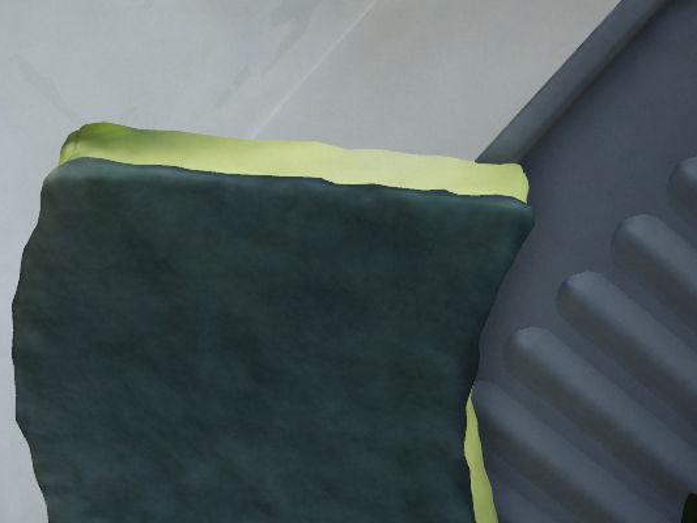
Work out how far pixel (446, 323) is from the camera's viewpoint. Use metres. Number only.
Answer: 0.143
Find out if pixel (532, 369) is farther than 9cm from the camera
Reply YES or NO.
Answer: YES
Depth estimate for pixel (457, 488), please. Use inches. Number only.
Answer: 5.9
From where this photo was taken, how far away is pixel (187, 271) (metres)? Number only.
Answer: 0.138
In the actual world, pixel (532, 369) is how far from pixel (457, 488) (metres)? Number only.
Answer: 0.030
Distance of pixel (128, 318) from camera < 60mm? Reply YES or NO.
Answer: NO
